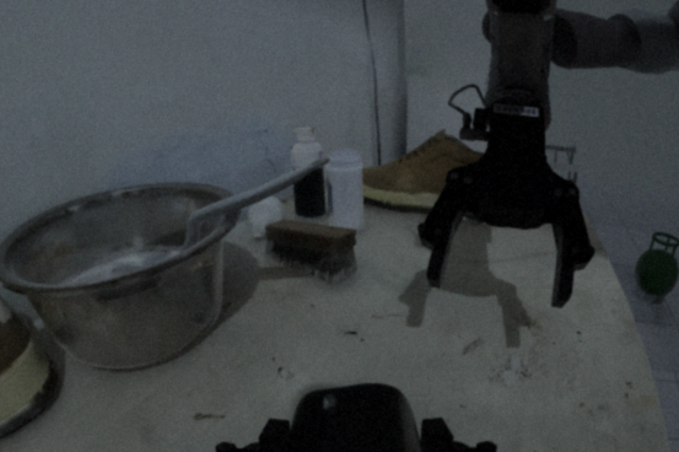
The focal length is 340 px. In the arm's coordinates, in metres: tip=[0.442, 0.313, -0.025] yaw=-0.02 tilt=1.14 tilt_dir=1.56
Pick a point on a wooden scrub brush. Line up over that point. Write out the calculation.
Wooden scrub brush: pixel (297, 246)
Spot straight below the gripper: (355, 442)
Gap right in the picture ~ -0.058 m
Gap up in the picture ~ 0.227 m
Picture right, in the arm's axes = (cos(yaw), sin(yaw)) = (cos(-0.02), sin(-0.02)) = (1.000, -0.020)
Picture up, in the arm's axes = (-sin(yaw), cos(yaw)) = (0.020, 1.000)
Move = gap right * picture right + gap up * picture up = -0.058 * (1.000, -0.020) + 0.227 * (0.020, 1.000) = (-0.053, 0.228) m
Target = tip + move = (0.442, 0.313) + (-0.053, 0.228) = (0.389, 0.541) m
Distance to move = sqrt((-0.053)**2 + 0.228**2) = 0.234 m
Already lined up (within 0.02 m)? 0.234 >= 0.02, so no
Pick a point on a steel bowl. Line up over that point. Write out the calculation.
Steel bowl: pixel (106, 226)
Spot straight below the gripper: (355, 442)
Gap right in the picture ~ -0.256 m
Gap up in the picture ~ 0.185 m
Picture right, in the arm's axes = (cos(yaw), sin(yaw)) = (cos(-0.02), sin(-0.02)) = (1.000, -0.020)
Picture up, in the arm's axes = (-sin(yaw), cos(yaw)) = (0.020, 1.000)
Move = gap right * picture right + gap up * picture up = -0.256 * (1.000, -0.020) + 0.185 * (0.020, 1.000) = (-0.252, 0.190) m
Target = tip + move = (0.442, 0.313) + (-0.252, 0.190) = (0.190, 0.503) m
Distance to move = sqrt((-0.252)**2 + 0.190**2) = 0.316 m
Already lined up (within 0.02 m)? 0.316 >= 0.02, so no
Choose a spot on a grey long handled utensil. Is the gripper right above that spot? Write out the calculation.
Grey long handled utensil: pixel (241, 199)
Spot straight below the gripper: (355, 442)
Gap right in the picture ~ -0.079 m
Gap up in the picture ~ 0.139 m
Picture right, in the arm's axes = (cos(yaw), sin(yaw)) = (cos(-0.02), sin(-0.02)) = (1.000, -0.020)
Picture up, in the arm's axes = (-sin(yaw), cos(yaw)) = (0.020, 1.000)
Move = gap right * picture right + gap up * picture up = -0.079 * (1.000, -0.020) + 0.139 * (0.020, 1.000) = (-0.076, 0.141) m
Target = tip + move = (0.442, 0.313) + (-0.076, 0.141) = (0.366, 0.454) m
Distance to move = sqrt((-0.076)**2 + 0.141**2) = 0.160 m
Lined up (within 0.02 m)? 0.160 >= 0.02, so no
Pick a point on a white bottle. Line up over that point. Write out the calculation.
White bottle: pixel (350, 173)
Spot straight below the gripper: (355, 442)
Gap right in the picture ~ -0.004 m
Gap up in the picture ~ 0.326 m
Picture right, in the arm's axes = (cos(yaw), sin(yaw)) = (cos(-0.02), sin(-0.02)) = (1.000, -0.020)
Picture up, in the arm's axes = (-sin(yaw), cos(yaw)) = (0.020, 1.000)
Move = gap right * picture right + gap up * picture up = -0.004 * (1.000, -0.020) + 0.326 * (0.020, 1.000) = (0.003, 0.326) m
Target = tip + move = (0.442, 0.313) + (0.003, 0.326) = (0.445, 0.639) m
Distance to move = sqrt(0.003**2 + 0.326**2) = 0.326 m
Already lined up (within 0.02 m)? 0.326 >= 0.02, so no
